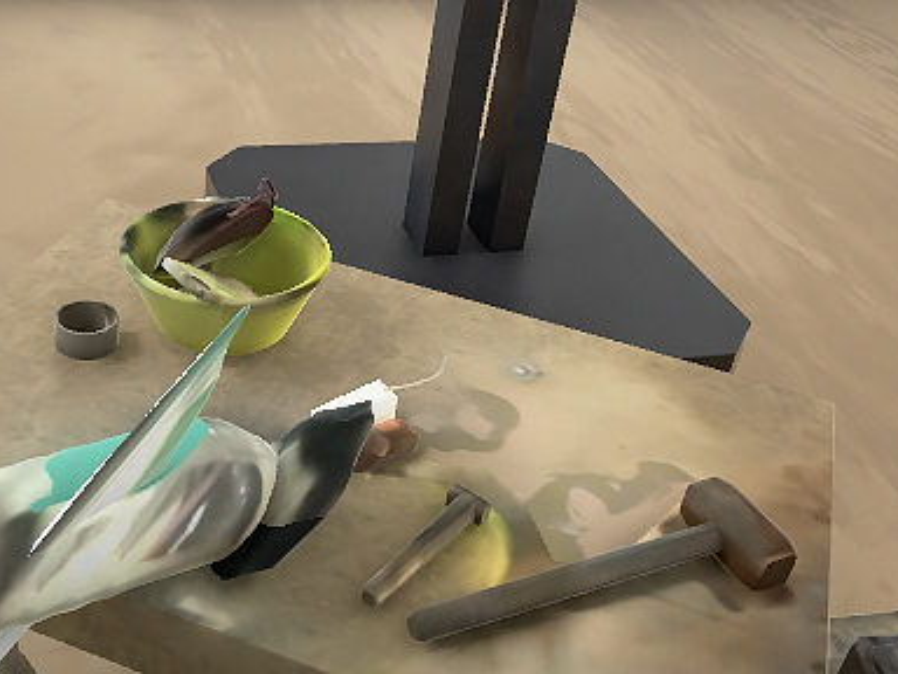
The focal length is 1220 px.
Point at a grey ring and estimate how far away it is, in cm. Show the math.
Location: (68, 338)
Opposite edges: (53, 329), (118, 329)
Span in pixels = 118 − 53 = 65 px
True span ≈ 5.5 cm
Depth = focal length × true span ÷ span in pixels = 1220 × 5.5 ÷ 65 = 103.2 cm
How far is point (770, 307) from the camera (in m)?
2.08
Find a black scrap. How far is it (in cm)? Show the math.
Location: (305, 480)
Opposite edges: (251, 573), (345, 404)
Span in pixels = √((345 − 251)² + (573 − 404)²) = 193 px
True span ≈ 14.6 cm
Depth = focal length × true span ÷ span in pixels = 1220 × 14.6 ÷ 193 = 92.3 cm
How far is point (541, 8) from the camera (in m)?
1.44
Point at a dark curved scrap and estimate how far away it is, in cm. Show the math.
Location: (230, 221)
Opposite edges: (201, 208), (224, 257)
Span in pixels = √((224 − 201)² + (257 − 208)²) = 54 px
True span ≈ 4.8 cm
Depth = focal length × true span ÷ span in pixels = 1220 × 4.8 ÷ 54 = 108.4 cm
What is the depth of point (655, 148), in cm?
258.0
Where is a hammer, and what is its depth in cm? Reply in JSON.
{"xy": [744, 534], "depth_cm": 91.1}
